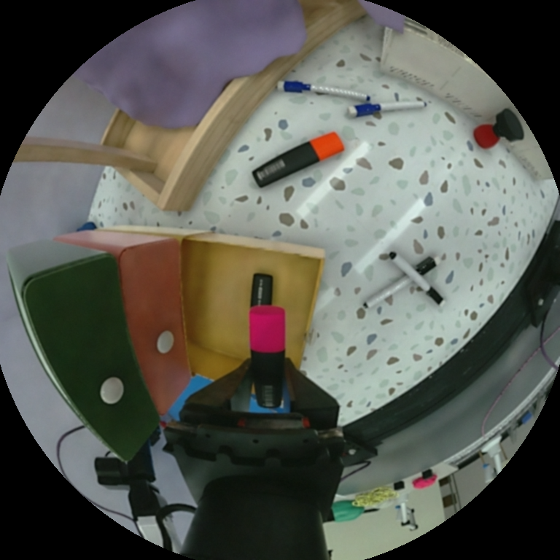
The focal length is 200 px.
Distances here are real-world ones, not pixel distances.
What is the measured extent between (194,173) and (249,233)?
10.0 centimetres

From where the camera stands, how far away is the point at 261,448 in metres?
0.062

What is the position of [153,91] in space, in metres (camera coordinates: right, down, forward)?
(-0.153, -0.228, 0.131)

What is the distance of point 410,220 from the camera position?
7.52 inches

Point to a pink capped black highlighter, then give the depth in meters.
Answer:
(263, 367), 0.144 meters

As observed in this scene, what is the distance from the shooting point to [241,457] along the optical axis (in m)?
0.061

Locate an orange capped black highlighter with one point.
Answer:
(290, 165)

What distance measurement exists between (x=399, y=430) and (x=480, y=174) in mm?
464

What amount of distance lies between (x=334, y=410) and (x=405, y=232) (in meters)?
0.203

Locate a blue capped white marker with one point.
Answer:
[411, 104]

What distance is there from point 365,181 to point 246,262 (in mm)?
169

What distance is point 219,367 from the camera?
0.261 m

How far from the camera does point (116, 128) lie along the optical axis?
0.615 ft

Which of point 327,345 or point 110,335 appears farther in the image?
point 327,345

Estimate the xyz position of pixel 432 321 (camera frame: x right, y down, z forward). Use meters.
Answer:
(0.208, 0.057, 0.216)

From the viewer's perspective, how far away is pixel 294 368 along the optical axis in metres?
0.132

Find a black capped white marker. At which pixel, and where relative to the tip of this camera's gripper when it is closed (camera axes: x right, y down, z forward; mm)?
(370, 302), offset (115, -53, 59)

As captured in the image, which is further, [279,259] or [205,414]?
[279,259]

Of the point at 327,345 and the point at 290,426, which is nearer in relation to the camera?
the point at 290,426

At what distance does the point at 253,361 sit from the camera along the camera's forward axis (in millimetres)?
145

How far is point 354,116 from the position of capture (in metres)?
0.169
